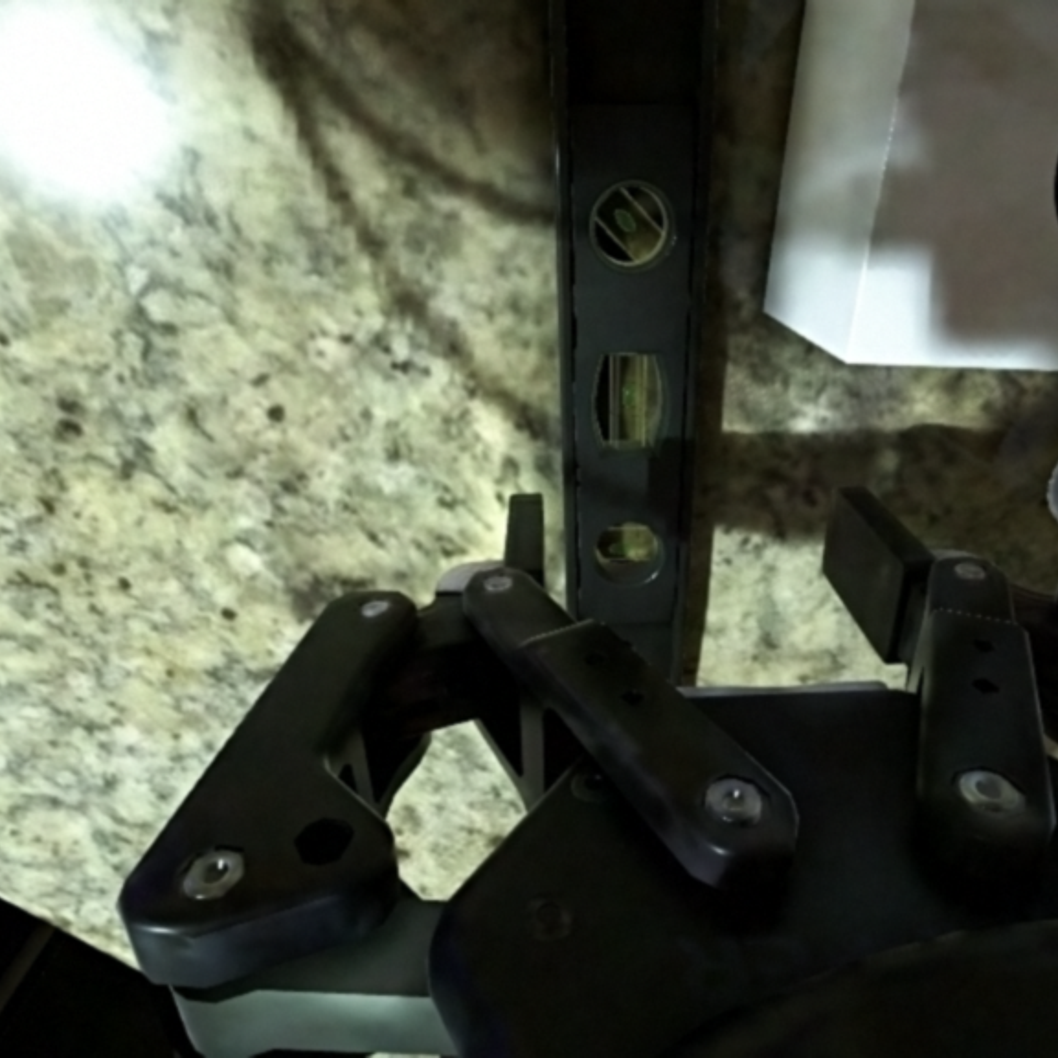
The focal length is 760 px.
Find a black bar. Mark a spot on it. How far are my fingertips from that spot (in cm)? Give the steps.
Where the fingertips would meet: at (681, 517), depth ≈ 17.2 cm
Black bar: at (603, 140), depth ≈ 18.4 cm
Forward = object depth - fingertip depth = 18.4 - 17.2 = 1.2 cm
Right of the fingertips ≈ -1.8 cm
Down from the fingertips ≈ -9.2 cm
Straight-line distance = √(forward² + right² + down²) = √(1.2² + (-1.8)² + (-9.2)²) = 9.5 cm
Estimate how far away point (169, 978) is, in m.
0.068
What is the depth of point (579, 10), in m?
0.176
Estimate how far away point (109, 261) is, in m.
0.205
